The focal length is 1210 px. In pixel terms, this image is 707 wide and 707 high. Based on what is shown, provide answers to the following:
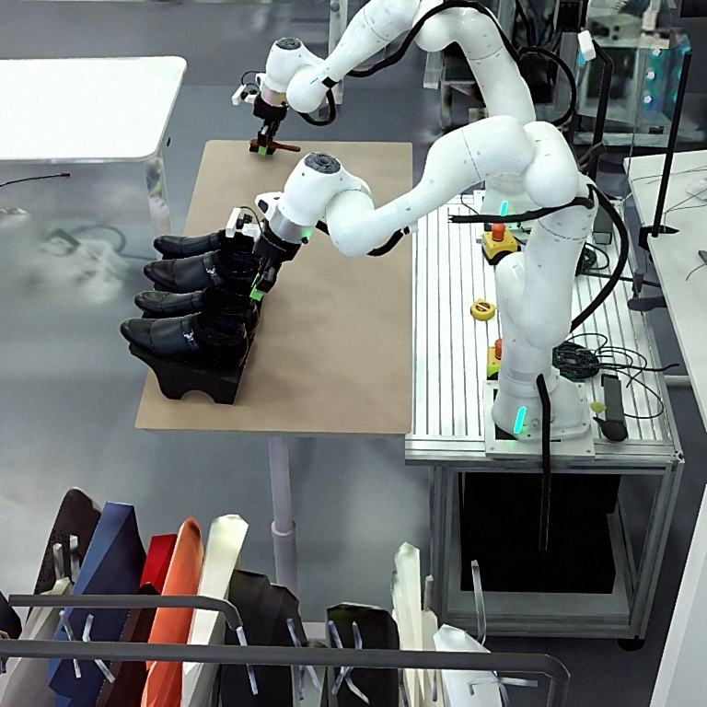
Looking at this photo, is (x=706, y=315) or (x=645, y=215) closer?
(x=706, y=315)

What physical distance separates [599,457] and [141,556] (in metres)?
1.240

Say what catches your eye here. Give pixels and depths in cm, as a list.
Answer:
- black shoe stand (192, 376): 261.6 cm

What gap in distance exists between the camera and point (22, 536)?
139.26 inches

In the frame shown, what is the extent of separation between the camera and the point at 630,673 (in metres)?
3.160

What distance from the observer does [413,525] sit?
11.666 ft

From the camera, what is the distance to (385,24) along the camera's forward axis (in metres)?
3.020

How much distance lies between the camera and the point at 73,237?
4.697m

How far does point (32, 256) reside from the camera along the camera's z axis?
4601 mm

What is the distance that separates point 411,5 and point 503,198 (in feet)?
1.954

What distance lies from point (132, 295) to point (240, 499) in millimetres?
1114

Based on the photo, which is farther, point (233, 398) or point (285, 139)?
point (285, 139)

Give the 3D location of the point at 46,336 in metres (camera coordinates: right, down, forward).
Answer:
(-1.076, -0.060, 4.236)

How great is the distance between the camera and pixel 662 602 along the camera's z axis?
131.24 inches

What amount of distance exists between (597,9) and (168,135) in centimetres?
188.7

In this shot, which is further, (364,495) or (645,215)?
(364,495)

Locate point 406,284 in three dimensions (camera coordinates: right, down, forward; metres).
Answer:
(0.130, -0.169, 2.974)

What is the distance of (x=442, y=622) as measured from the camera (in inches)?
121.90
